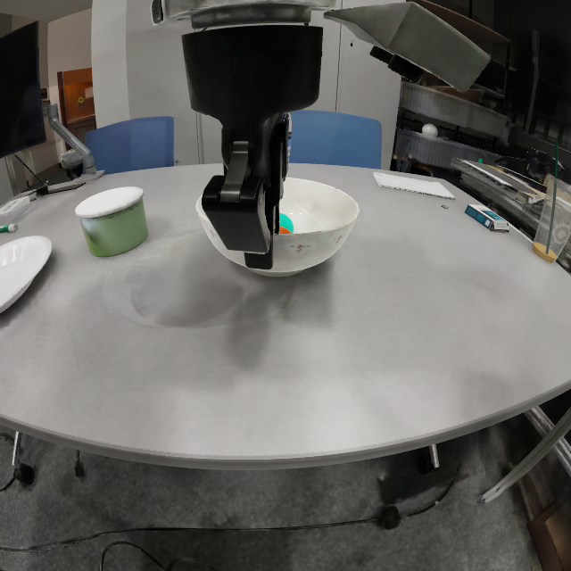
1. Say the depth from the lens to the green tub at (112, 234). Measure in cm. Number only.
31.8
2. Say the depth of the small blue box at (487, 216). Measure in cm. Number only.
49.2
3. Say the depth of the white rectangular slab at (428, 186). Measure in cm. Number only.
67.6
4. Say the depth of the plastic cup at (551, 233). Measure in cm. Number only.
36.8
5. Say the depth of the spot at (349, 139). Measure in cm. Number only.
95.6
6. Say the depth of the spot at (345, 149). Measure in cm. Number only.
97.1
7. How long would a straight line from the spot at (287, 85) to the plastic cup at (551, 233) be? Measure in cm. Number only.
57.2
